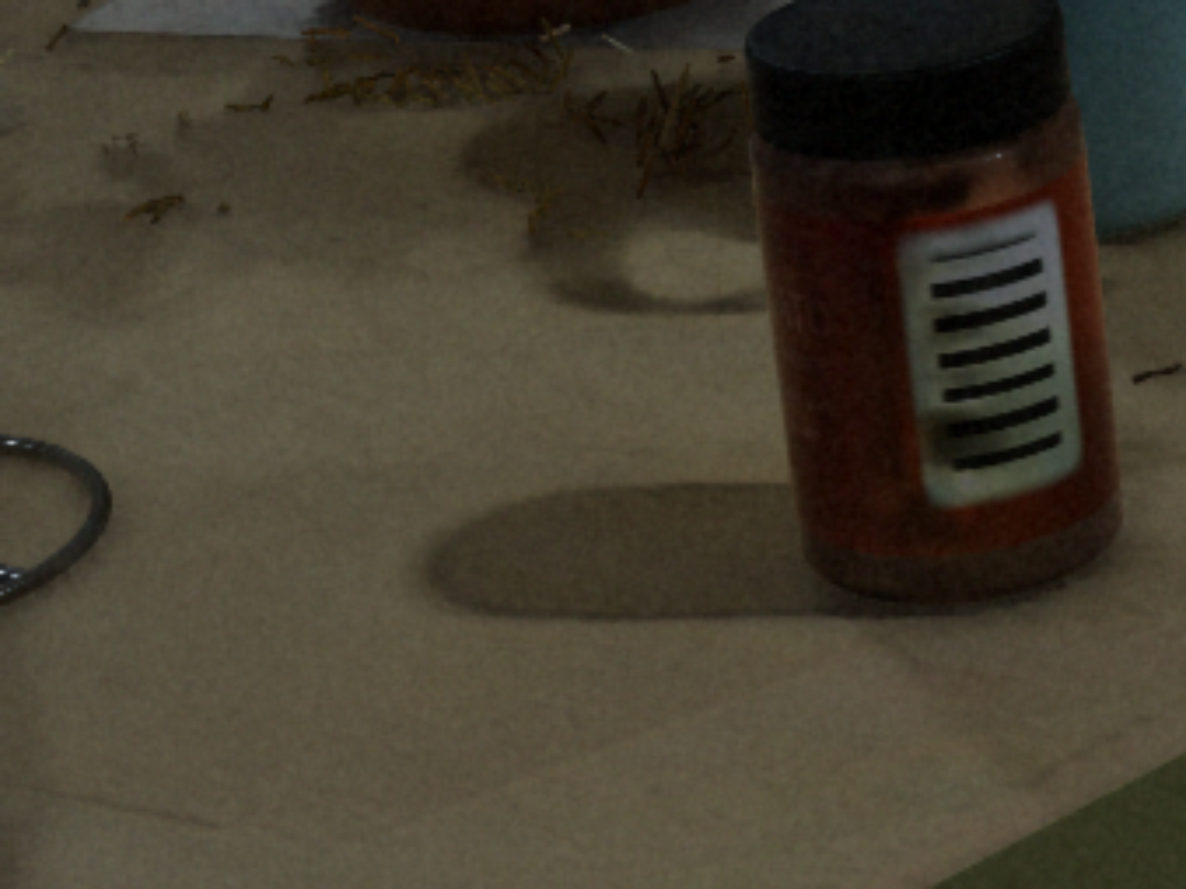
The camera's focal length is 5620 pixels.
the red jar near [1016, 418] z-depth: 4.1 feet
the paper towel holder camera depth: 4.3 feet
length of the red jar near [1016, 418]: 0.3 feet
